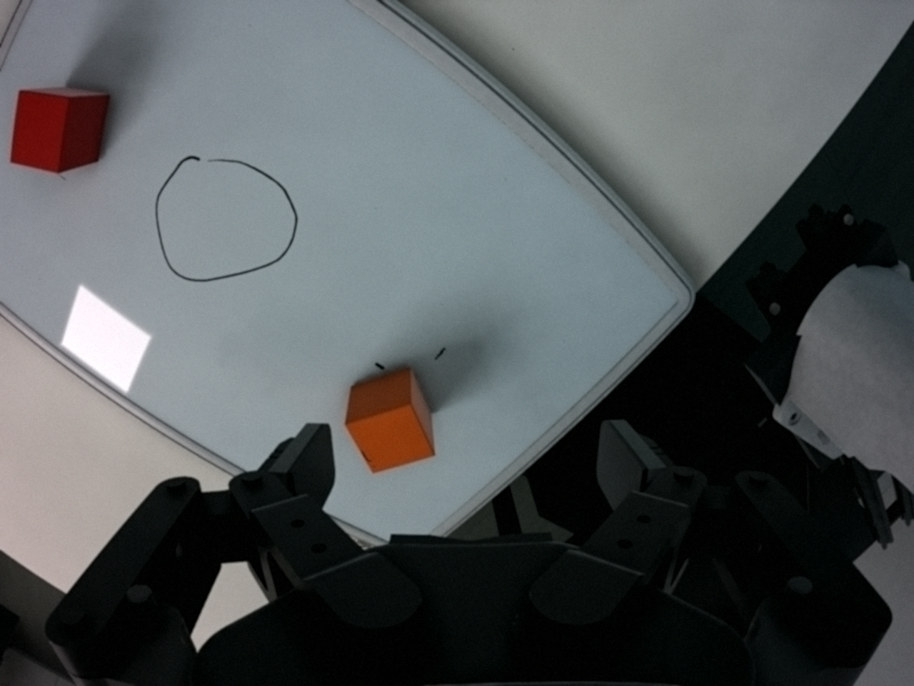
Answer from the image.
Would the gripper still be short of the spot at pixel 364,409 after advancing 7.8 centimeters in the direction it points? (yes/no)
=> yes
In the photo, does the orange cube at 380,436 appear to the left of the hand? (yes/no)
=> yes
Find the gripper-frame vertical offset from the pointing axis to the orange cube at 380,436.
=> It's 6.7 centimeters down in the gripper's frame.
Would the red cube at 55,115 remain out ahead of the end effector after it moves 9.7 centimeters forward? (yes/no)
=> no
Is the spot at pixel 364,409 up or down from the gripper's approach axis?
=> It's down.
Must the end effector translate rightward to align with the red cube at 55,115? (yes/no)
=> no
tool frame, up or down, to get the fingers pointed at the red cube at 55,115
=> Move the gripper up.
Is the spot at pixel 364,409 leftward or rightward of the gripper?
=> That's left.
